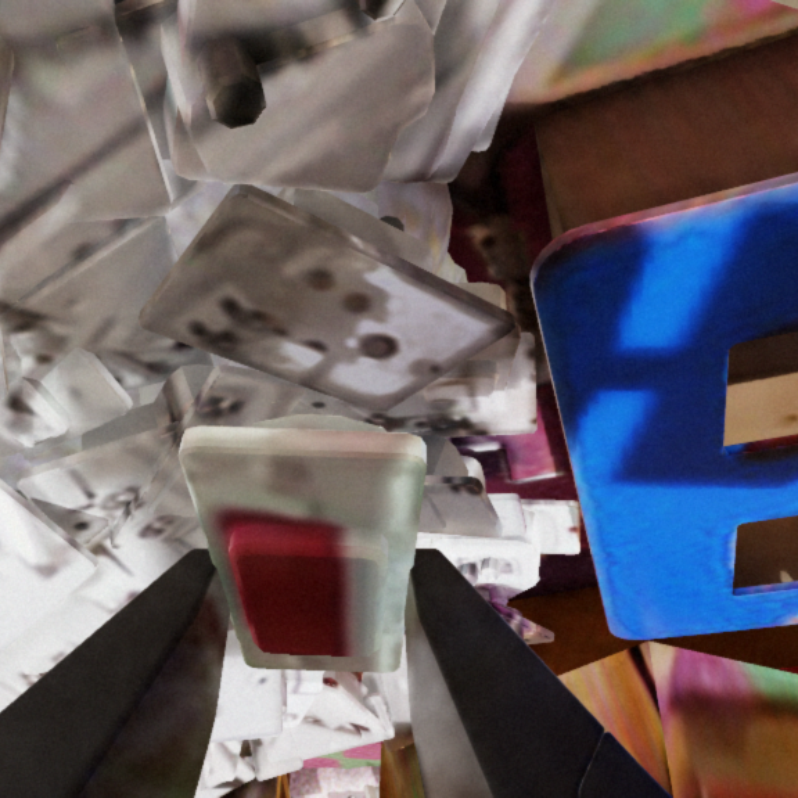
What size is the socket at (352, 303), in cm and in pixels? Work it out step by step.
Actual span ≈ 5.7 cm
Opposite edges: (189, 244), (483, 350)
Apparent span = √((483 − 189)² + (350 − 244)²) = 313 px
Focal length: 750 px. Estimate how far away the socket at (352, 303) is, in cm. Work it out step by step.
Distance = focal length × actual span ÷ apparent span = 750 × 5.7 ÷ 313 = 13.7 cm
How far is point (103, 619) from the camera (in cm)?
18.5
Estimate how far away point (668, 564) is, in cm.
17.5
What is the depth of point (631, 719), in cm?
20.9
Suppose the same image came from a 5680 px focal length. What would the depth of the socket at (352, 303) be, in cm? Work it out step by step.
Distance = focal length × actual span ÷ apparent span = 5680 × 5.7 ÷ 313 = 103.4 cm
